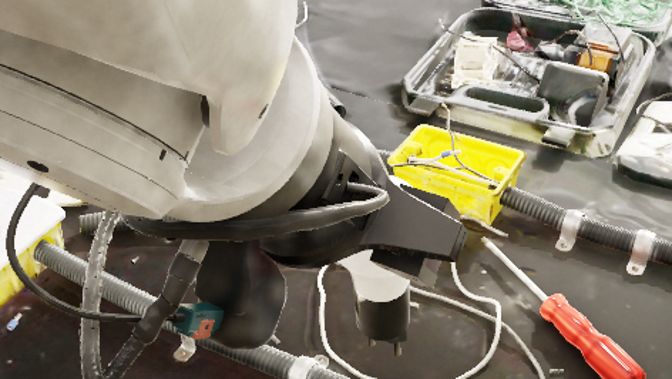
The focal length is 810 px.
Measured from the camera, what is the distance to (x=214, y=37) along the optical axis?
175 millimetres

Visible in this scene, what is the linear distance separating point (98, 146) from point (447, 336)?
47.1 centimetres

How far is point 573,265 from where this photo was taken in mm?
680

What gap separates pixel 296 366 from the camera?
593mm

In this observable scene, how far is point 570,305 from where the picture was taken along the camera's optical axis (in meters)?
0.646

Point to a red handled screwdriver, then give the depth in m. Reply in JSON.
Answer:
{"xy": [607, 365], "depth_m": 0.574}

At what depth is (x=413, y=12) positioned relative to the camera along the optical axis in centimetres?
110.6

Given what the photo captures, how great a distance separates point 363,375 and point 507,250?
18.6 cm

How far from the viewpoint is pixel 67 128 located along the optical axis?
7.77 inches

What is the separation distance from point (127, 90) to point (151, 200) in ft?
0.104

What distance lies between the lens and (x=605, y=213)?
2.390 ft

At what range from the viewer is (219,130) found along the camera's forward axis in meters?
0.212

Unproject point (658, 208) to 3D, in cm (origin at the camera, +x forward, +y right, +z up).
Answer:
(72.8, 29.1, -1.7)

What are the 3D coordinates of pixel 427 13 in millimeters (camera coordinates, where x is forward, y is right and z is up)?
(1100, 125, 239)

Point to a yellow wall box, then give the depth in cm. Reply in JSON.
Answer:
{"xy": [480, 160], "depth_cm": 76.3}

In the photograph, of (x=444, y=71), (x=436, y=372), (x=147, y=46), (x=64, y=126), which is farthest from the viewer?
(x=444, y=71)

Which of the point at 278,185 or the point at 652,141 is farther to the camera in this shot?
the point at 652,141

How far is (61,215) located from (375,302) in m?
0.356
